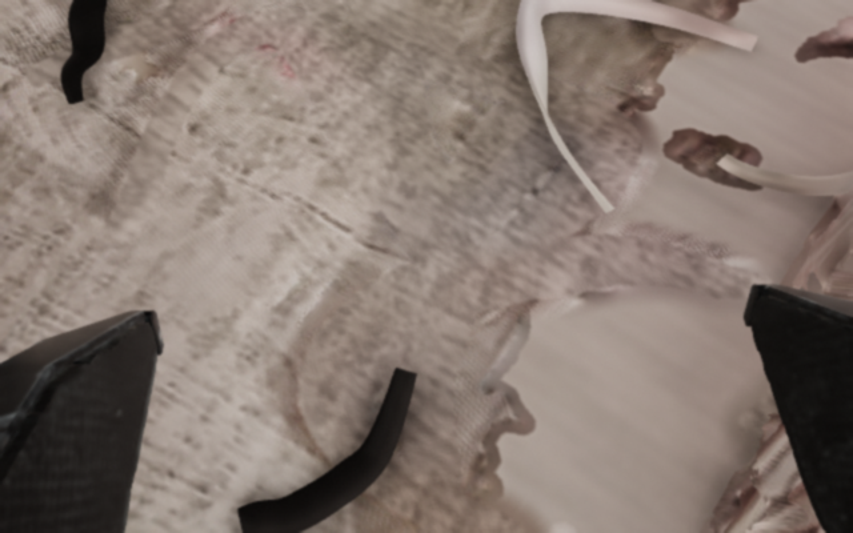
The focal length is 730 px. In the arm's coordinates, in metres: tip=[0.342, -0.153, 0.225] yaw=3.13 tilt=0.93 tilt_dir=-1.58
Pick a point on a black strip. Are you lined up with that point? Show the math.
Black strip: at (284, 513)
Going straight down, the gripper lands at: (422, 453)
Offset right in the image ≈ -0.047 m
Offset up in the image ≈ -0.020 m
Image right, in the arm's axes = (cos(yaw), sin(yaw)) = (cos(3.13), sin(3.13)) = (-1.000, 0.012)
Image up, in the arm's axes = (-sin(yaw), cos(yaw)) = (-0.012, -1.000)
Move = offset right * image right + offset up * image up = -0.047 * (-1.000, 0.012) + (-0.020) * (-0.012, -1.000) = (0.047, 0.019) m
New position = tip + move = (0.342, -0.153) + (0.047, 0.019) = (0.389, -0.134) m
Length of the move = sqrt(0.047^2 + 0.019^2) = 0.051 m
Lined up (within 0.02 m)? 0.051 >= 0.02, so no
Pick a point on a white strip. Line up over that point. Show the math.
White strip: at (656, 12)
Going straight down, the gripper lands at: (422, 453)
Offset right in the image ≈ 0.113 m
Offset up in the image ≈ 0.192 m
Image right, in the arm's axes = (cos(yaw), sin(yaw)) = (cos(3.13), sin(3.13)) = (-1.000, 0.012)
Image up, in the arm's axes = (-sin(yaw), cos(yaw)) = (-0.012, -1.000)
Move = offset right * image right + offset up * image up = 0.113 * (-1.000, 0.012) + 0.192 * (-0.012, -1.000) = (-0.115, -0.191) m
New position = tip + move = (0.342, -0.153) + (-0.115, -0.191) = (0.227, -0.344) m
Length of the move = sqrt((-0.115)^2 + (-0.191)^2) = 0.223 m
Already lined up (within 0.02 m)? 0.223 >= 0.02, so no
